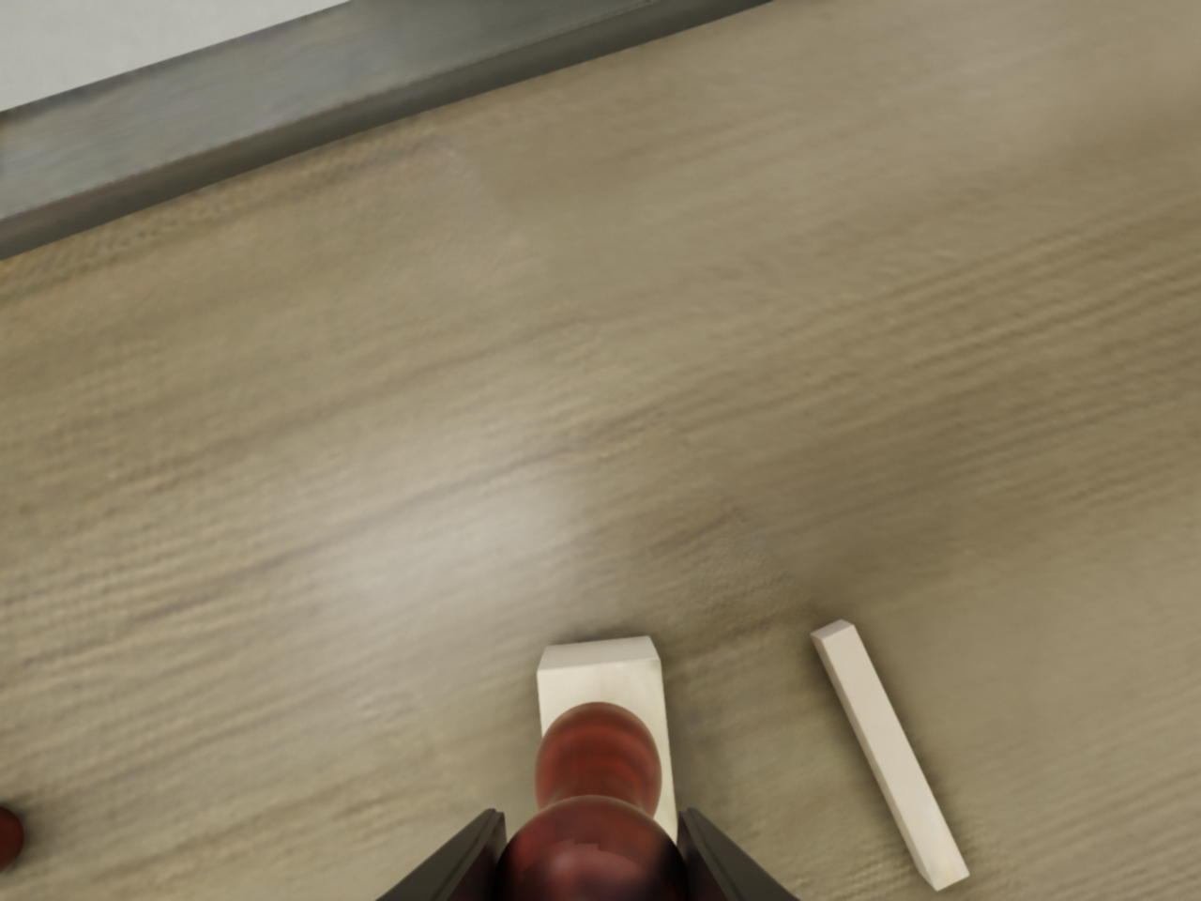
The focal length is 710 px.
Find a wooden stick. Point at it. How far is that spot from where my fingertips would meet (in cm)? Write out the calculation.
Where the fingertips would meet: at (585, 830), depth ≈ 10.7 cm
Wooden stick: at (893, 773), depth ≈ 18.1 cm
Forward = object depth - fingertip depth = 18.1 - 10.7 = 7.4 cm
Right of the fingertips ≈ 7.7 cm
Down from the fingertips ≈ 2.5 cm
Distance = sqrt(forward^2 + right^2 + down^2) = sqrt(7.4^2 + 7.7^2 + 2.5^2) = 11.0 cm
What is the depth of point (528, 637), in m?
0.193
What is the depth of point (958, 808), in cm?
19.0
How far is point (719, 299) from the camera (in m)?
0.201
